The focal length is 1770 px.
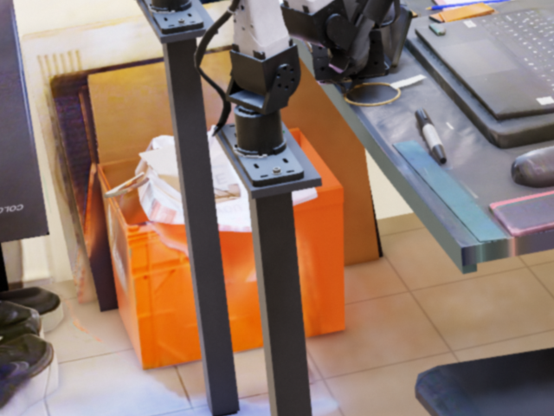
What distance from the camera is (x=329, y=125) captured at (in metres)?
3.675

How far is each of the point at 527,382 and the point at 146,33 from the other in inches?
60.55

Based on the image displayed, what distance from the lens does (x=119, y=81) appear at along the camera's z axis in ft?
11.700

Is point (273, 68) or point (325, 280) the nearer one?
point (273, 68)

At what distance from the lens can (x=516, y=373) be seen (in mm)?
2293

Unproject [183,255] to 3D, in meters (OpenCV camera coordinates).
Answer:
(-0.176, 0.088, 3.322)

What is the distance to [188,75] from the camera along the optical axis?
2958 millimetres

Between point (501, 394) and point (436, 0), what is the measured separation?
83.2 centimetres

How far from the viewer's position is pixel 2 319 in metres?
3.489

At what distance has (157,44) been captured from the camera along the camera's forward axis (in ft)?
11.754

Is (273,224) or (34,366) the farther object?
(34,366)

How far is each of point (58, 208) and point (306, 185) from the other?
1416 millimetres

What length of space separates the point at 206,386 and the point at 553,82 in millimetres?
1084

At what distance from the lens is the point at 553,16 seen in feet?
8.738

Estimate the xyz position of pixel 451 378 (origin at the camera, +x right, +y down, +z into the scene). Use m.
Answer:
(0.226, 0.220, 2.295)

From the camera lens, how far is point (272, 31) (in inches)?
90.15

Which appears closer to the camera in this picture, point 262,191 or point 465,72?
point 262,191
